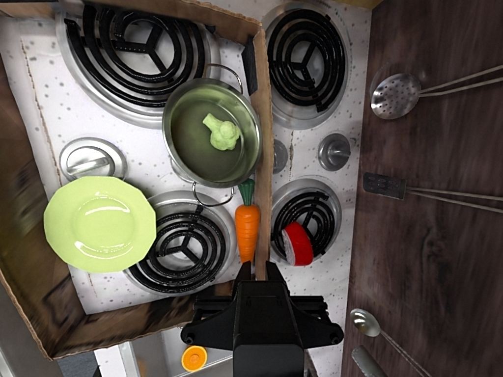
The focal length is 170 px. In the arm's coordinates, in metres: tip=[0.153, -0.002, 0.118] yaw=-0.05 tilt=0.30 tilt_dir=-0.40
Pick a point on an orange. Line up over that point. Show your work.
Orange: pixel (197, 356)
Where the gripper would land: (248, 255)
Error right in the picture: about -0.074 m
Error up in the picture: about -0.217 m
Picture right, in the arm's axes = (cos(yaw), sin(yaw)) = (cos(-0.05), sin(-0.05)) = (0.999, -0.050)
Picture up, in the arm's axes = (-sin(yaw), cos(yaw)) = (0.050, 0.999)
Move = error right * picture right + error up * picture up = -0.074 * (0.999, -0.050) + (-0.217) * (0.050, 0.999) = (-0.085, -0.213) m
Goal = tip + move = (0.153, -0.002) + (-0.085, -0.213) = (0.068, -0.215) m
Length of the move = sqrt((-0.085)^2 + (-0.213)^2) = 0.229 m
Lined up to begin with (within 0.02 m)? 0.229 >= 0.02, so no
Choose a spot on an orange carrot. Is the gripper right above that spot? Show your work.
Orange carrot: pixel (250, 221)
Where the gripper would land: (248, 255)
Error right in the picture: about 0.000 m
Error up in the picture: about 0.048 m
Picture right, in the arm's axes = (cos(yaw), sin(yaw)) = (cos(-0.05), sin(-0.05)) = (0.999, -0.050)
Picture up, in the arm's axes = (-sin(yaw), cos(yaw)) = (0.050, 0.999)
Move = error right * picture right + error up * picture up = 0.000 * (0.999, -0.050) + 0.048 * (0.050, 0.999) = (0.002, 0.048) m
Goal = tip + move = (0.153, -0.002) + (0.002, 0.048) = (0.155, 0.046) m
Length of the move = sqrt(0.002^2 + 0.048^2) = 0.048 m
Lined up (within 0.02 m)? 0.048 >= 0.02, so no
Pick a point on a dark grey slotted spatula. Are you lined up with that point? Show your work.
Dark grey slotted spatula: pixel (366, 185)
Where the gripper would land: (248, 255)
Error right in the picture: about 0.155 m
Error up in the picture: about 0.082 m
Picture right, in the arm's axes = (cos(yaw), sin(yaw)) = (cos(-0.05), sin(-0.05)) = (0.999, -0.050)
Picture up, in the arm's axes = (-sin(yaw), cos(yaw)) = (0.050, 0.999)
Move = error right * picture right + error up * picture up = 0.155 * (0.999, -0.050) + 0.082 * (0.050, 0.999) = (0.159, 0.074) m
Goal = tip + move = (0.153, -0.002) + (0.159, 0.074) = (0.312, 0.072) m
Length of the move = sqrt(0.159^2 + 0.074^2) = 0.175 m
Lined up (within 0.02 m)? 0.175 >= 0.02, so no
